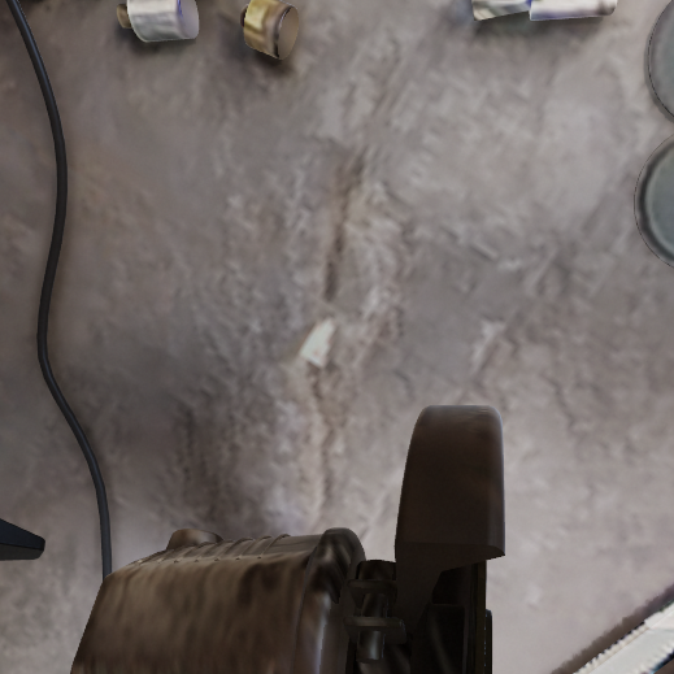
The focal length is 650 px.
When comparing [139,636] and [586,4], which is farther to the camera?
[586,4]

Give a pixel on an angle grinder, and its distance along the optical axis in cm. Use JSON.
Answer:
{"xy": [268, 646], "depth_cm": 12.2}

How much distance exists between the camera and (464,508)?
4.03 inches

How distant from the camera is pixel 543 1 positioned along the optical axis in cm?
32.9

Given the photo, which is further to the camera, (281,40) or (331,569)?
(281,40)

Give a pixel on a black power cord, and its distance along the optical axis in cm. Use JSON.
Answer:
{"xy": [56, 122], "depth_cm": 38.5}

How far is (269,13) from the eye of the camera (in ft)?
1.164

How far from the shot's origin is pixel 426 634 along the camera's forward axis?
0.132m

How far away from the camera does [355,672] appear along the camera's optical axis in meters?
0.122

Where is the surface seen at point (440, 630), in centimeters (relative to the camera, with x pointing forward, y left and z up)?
(13.3, -2.2, -6.3)

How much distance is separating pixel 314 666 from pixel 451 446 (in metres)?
0.050

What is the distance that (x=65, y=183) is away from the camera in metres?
0.395

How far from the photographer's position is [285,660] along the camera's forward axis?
0.392 ft

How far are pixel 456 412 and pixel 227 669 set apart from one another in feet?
0.221

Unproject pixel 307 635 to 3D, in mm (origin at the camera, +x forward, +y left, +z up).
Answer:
(123, 6, -58)

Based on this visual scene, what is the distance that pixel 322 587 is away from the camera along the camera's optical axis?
129 mm

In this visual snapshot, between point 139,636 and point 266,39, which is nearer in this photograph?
point 139,636

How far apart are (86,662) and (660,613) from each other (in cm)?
32.7
